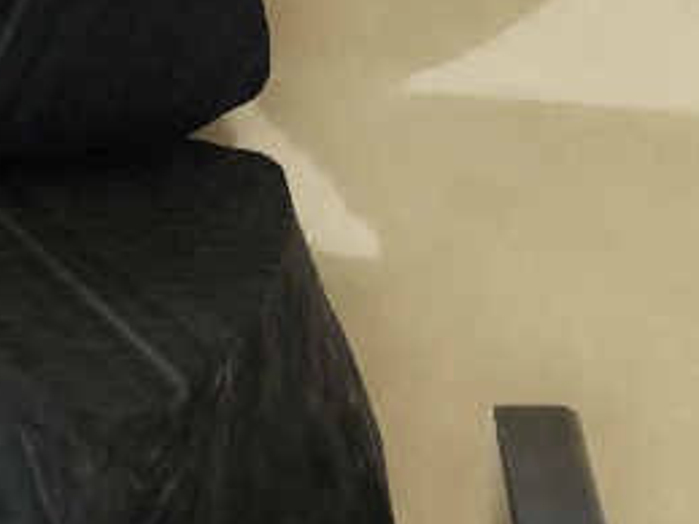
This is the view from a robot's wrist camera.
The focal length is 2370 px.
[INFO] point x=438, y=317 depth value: 223 millimetres
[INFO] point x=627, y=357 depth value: 226 millimetres
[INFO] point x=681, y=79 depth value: 223 millimetres
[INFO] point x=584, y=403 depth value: 226 millimetres
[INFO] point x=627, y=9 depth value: 221 millimetres
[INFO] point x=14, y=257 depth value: 169 millimetres
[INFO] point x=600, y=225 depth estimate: 224 millimetres
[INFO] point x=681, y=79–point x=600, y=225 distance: 15 millimetres
